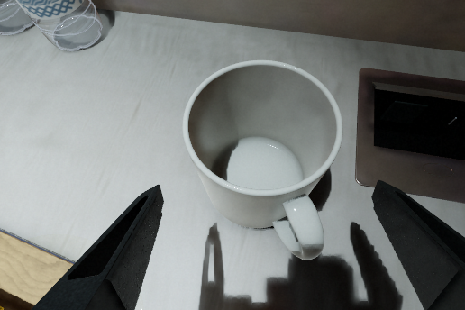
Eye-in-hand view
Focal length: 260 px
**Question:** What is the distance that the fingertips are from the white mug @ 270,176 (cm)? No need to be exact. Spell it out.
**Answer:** Ten centimetres

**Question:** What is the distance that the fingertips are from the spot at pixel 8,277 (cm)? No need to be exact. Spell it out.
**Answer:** Twenty-one centimetres

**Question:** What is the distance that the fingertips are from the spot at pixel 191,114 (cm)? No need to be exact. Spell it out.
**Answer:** Six centimetres

